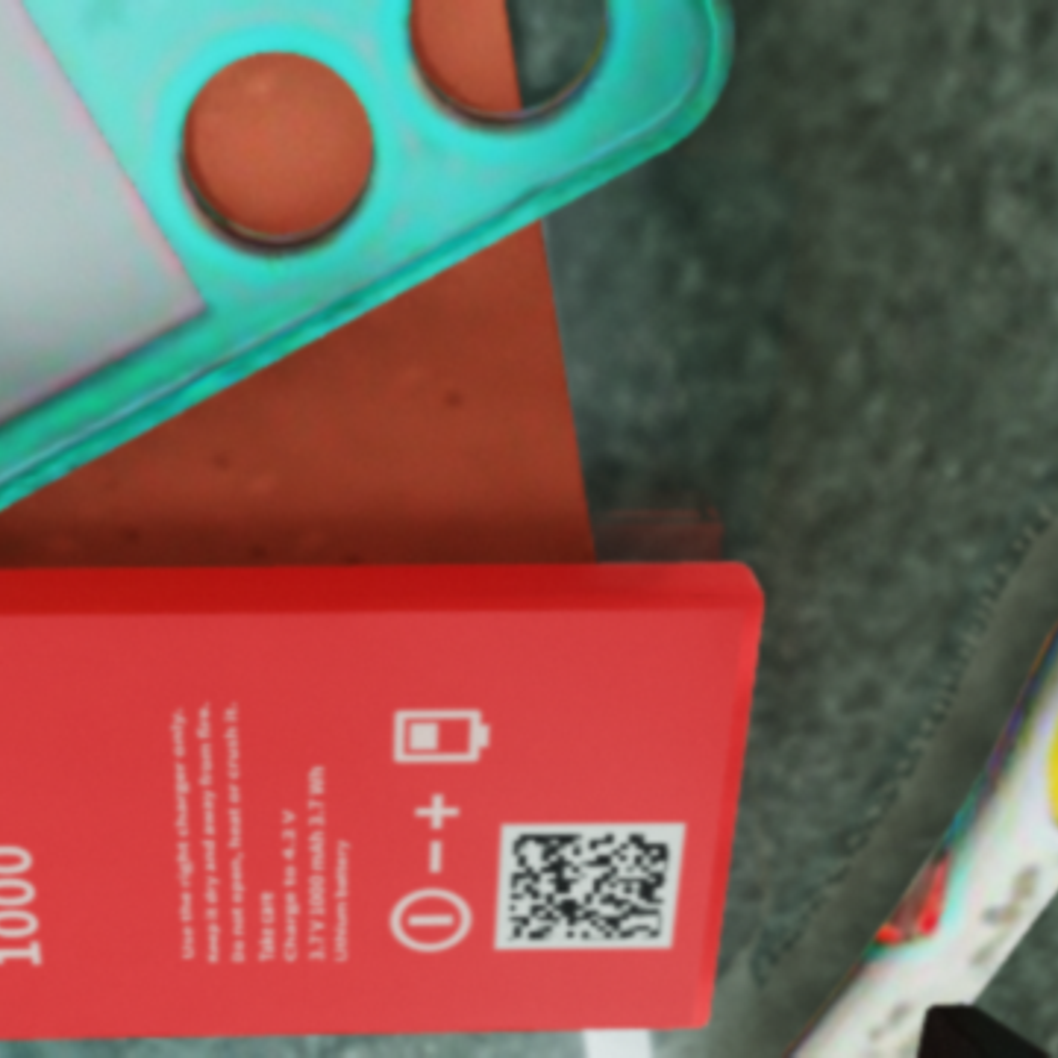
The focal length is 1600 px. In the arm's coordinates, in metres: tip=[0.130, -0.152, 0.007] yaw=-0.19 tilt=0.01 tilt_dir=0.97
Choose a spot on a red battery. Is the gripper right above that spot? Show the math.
Red battery: at (524, 827)
Where the gripper would land: (329, 900)
Error right in the image ≈ 0.015 m
Error up in the image ≈ 0.007 m
Image right, in the arm's axes = (cos(yaw), sin(yaw)) = (cos(-0.19), sin(-0.19)) = (0.982, -0.189)
Image up, in the arm's axes = (-sin(yaw), cos(yaw)) = (0.189, 0.982)
Move = error right × image right + error up × image up = 0.015 × (0.982, -0.189) + 0.007 × (0.189, 0.982) = (0.016, 0.004) m
New position = tip + move = (0.130, -0.152) + (0.016, 0.004) = (0.146, -0.148) m
Length of the move = √(0.016² + 0.004²) = 0.016 m
Lined up (within 0.02 m)? 0.016 < 0.02, so yes
